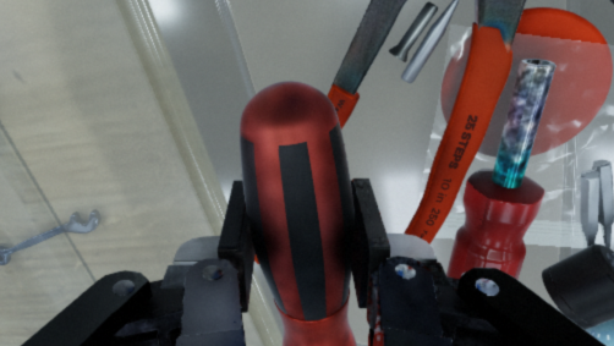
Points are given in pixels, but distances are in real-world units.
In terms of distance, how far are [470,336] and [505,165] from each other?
0.282 ft

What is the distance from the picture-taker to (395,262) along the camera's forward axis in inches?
3.88

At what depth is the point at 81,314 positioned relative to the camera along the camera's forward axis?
80mm

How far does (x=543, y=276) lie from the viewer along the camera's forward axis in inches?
7.47

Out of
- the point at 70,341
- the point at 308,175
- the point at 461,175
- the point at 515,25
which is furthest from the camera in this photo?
the point at 461,175

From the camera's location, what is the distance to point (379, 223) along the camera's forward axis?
112 millimetres

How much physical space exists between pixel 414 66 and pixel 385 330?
0.362 ft

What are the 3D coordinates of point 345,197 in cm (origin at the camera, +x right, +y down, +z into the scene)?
(1.0, 0.7, 11.0)

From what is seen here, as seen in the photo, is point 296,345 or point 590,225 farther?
point 590,225

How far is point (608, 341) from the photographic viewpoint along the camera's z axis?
0.622 ft

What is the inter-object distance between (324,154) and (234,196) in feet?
0.12

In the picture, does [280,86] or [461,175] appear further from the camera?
[461,175]

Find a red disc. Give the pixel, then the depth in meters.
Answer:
(552, 21), 0.141 meters

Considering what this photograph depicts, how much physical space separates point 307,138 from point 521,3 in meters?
0.09

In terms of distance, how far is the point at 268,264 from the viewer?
11.7 cm

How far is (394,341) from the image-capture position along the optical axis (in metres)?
0.07

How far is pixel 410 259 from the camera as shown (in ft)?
0.33

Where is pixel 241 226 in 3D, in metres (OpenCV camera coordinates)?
(-0.018, 0.015, 0.109)
